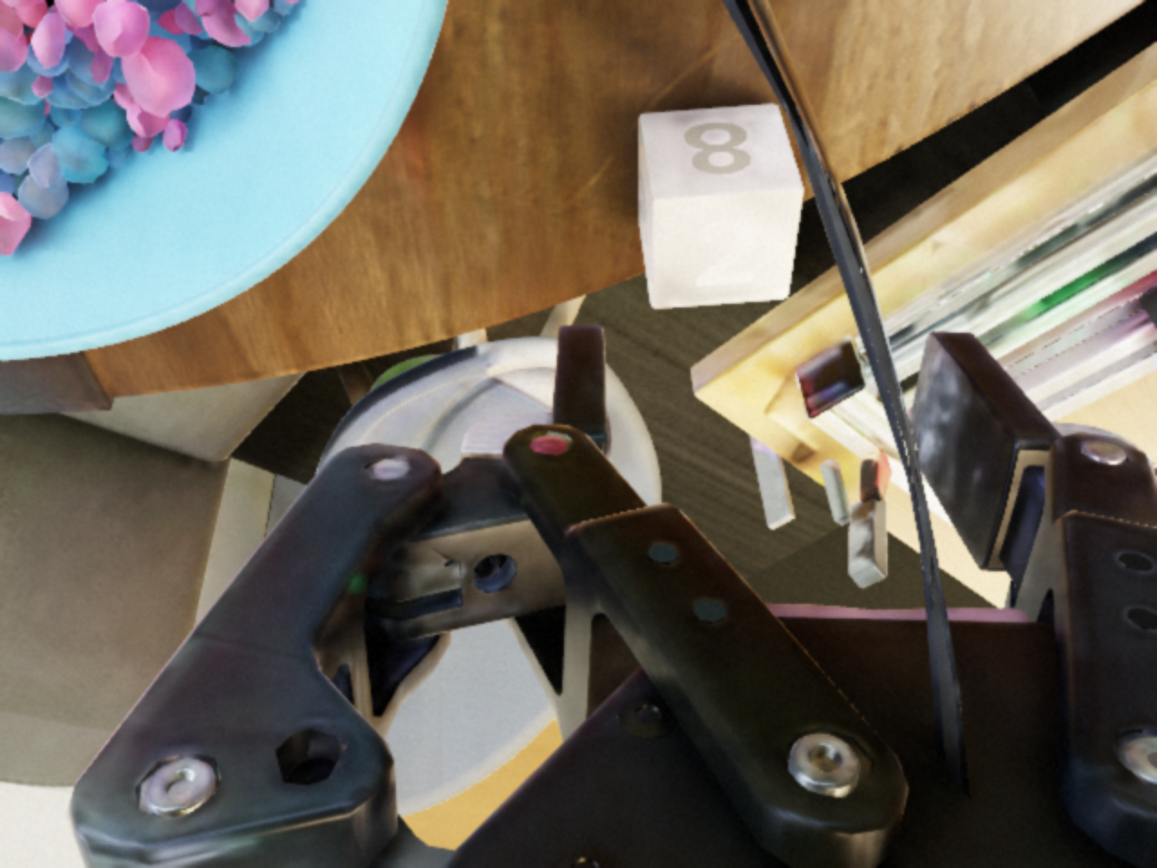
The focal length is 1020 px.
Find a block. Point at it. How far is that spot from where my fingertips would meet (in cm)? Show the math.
Where the fingertips would meet: at (753, 374), depth ≈ 17.2 cm
Block: at (747, 187), depth ≈ 19.5 cm
Forward = object depth - fingertip depth = 19.5 - 17.2 = 2.3 cm
Right of the fingertips ≈ 0.3 cm
Down from the fingertips ≈ -3.7 cm
Total distance = sqrt(forward^2 + right^2 + down^2) = sqrt(2.3^2 + 0.3^2 + (-3.7)^2) = 4.4 cm
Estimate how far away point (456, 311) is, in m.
0.255
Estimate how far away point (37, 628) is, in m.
1.095
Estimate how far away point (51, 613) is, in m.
1.111
